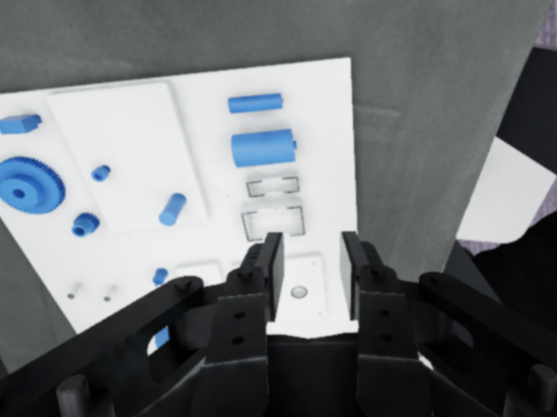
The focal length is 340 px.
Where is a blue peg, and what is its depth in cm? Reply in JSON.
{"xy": [167, 217], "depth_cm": 32.1}
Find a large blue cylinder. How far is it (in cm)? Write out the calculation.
Position in the image: (262, 151)
Edge pixels: (231, 151), (296, 144)
Span in pixels = √((296 - 231)² + (151 - 144)²) = 65 px
Actual span ≈ 6.2 cm
Distance from the camera = focal length × actual span / span in pixels = 340 × 6.2 / 65 = 32.4 cm
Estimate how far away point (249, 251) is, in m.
0.140
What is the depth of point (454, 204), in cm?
41.2
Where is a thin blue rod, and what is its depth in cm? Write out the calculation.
Position in the image: (266, 100)
Edge pixels: (228, 105), (282, 100)
Span in pixels = √((282 - 228)² + (105 - 100)²) = 54 px
Actual span ≈ 5.1 cm
Distance from the camera = focal length × actual span / span in pixels = 340 × 5.1 / 54 = 32.1 cm
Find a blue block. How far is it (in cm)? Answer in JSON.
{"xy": [25, 125], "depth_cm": 29.5}
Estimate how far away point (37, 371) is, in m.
0.070
